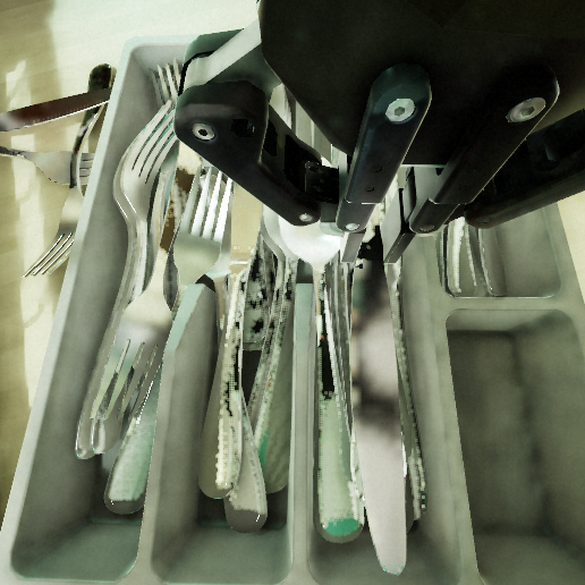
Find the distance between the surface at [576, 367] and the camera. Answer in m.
about 0.144 m
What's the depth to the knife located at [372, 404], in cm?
about 13.4 cm
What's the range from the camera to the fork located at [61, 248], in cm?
about 20.6 cm
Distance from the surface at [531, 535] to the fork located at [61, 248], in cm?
about 30.8 cm
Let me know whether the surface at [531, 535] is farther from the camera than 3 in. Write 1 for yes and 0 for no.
1
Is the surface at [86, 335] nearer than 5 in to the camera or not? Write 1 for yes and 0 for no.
0
